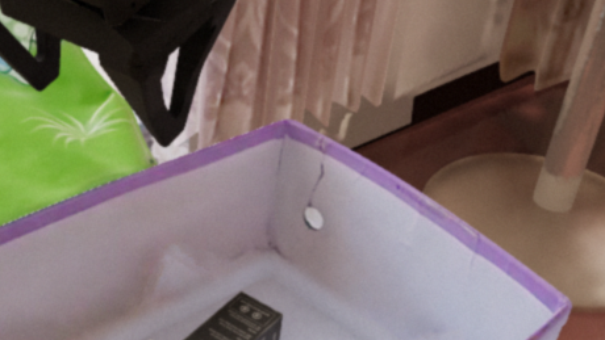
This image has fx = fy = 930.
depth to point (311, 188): 67.6 cm.
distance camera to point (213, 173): 63.7 cm.
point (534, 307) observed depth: 55.4 cm.
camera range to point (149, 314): 65.8 cm.
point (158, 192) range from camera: 60.8 cm.
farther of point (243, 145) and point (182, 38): Point (243, 145).
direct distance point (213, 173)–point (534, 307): 22.8 cm.
